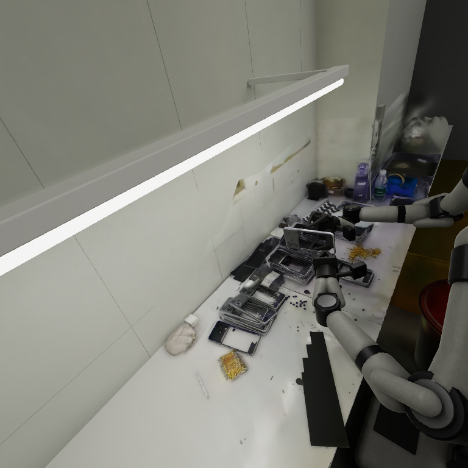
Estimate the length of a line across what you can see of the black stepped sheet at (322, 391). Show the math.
Real span ≈ 9.2 cm
Endpoints: (304, 396), (336, 388)
Apparent span = √((336 − 304)² + (396 − 388)²) = 33 px
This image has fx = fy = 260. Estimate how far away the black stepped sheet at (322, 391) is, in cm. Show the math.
Depth = focal length × real span ÷ apparent span = 260 × 9.2 ÷ 33 = 72.5 cm
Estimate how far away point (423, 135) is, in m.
1.768
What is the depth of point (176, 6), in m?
0.692
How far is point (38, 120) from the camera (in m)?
0.523
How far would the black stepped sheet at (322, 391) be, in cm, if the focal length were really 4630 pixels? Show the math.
Depth = focal length × real span ÷ apparent span = 4630 × 9.2 ÷ 33 = 1290.8 cm
